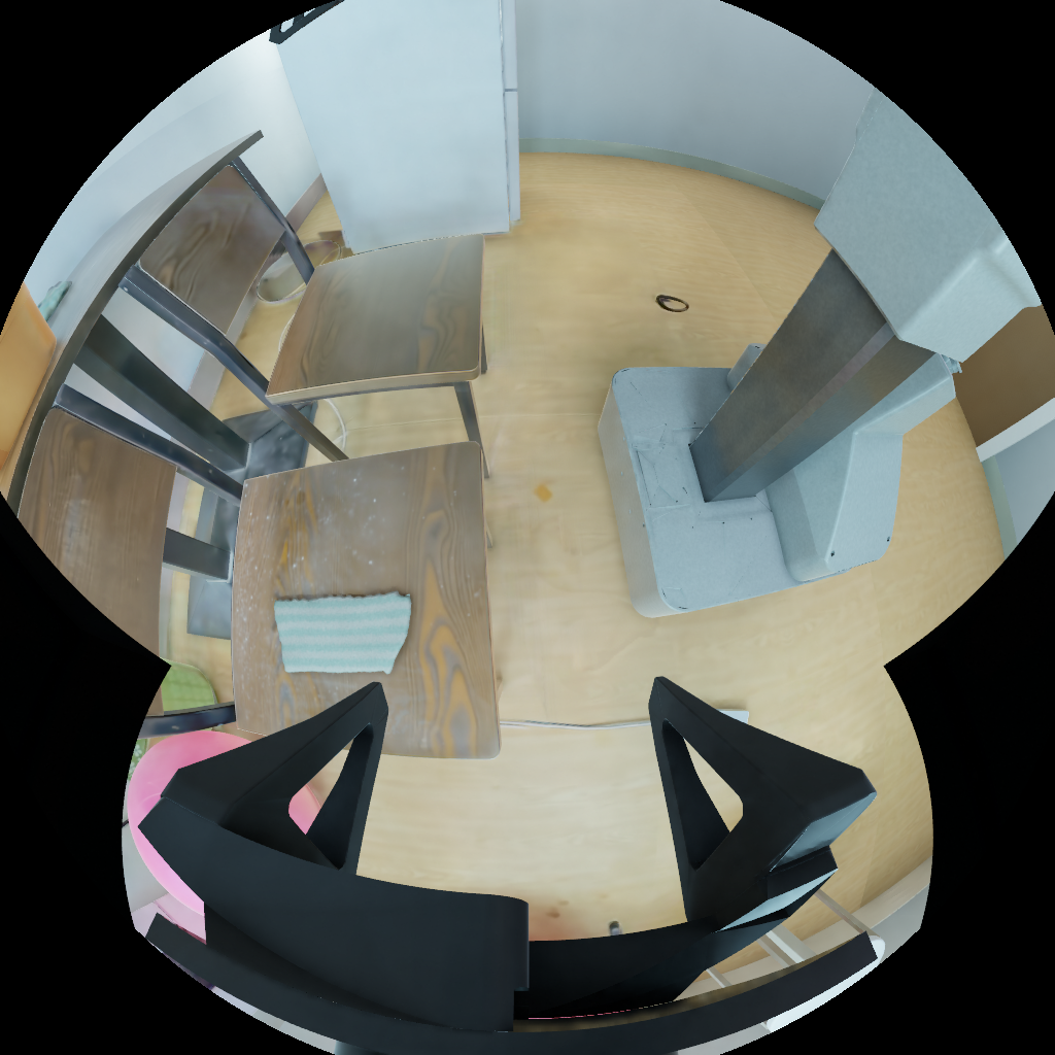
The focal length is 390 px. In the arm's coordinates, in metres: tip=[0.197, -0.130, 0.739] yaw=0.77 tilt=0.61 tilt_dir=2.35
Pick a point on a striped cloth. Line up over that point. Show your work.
Striped cloth: at (361, 648)
Where the gripper would land: (527, 642)
Offset right in the image ≈ -0.193 m
Offset up in the image ≈ -0.005 m
Image right, in the arm's axes = (cos(yaw), sin(yaw)) = (cos(0.77), sin(0.77)) = (0.718, 0.696)
Image up, in the arm's axes = (-sin(yaw), cos(yaw)) = (-0.696, 0.718)
Move = offset right × image right + offset up × image up = -0.193 × (0.718, 0.696) + (-0.005) × (-0.696, 0.718) = (-0.135, -0.138) m
Target = tip + move = (0.197, -0.130) + (-0.135, -0.138) = (0.062, -0.268) m
Length of the move = √((-0.135)² + (-0.138)²) = 0.193 m
Lined up before moving (within 0.02 m)? 0.193 ≥ 0.02, so no
